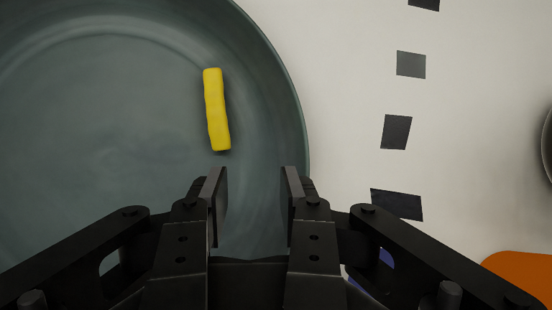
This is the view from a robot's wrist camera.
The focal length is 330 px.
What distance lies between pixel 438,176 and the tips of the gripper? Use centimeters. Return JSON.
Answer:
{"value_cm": 14.9}
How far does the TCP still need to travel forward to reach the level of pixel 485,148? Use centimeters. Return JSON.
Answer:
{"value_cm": 7.6}
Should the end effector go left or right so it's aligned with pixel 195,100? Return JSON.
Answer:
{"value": "left"}
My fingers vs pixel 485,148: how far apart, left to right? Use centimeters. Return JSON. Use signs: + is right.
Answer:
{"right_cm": 16.4}
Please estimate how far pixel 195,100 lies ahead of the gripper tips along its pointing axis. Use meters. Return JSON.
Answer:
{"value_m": 0.079}
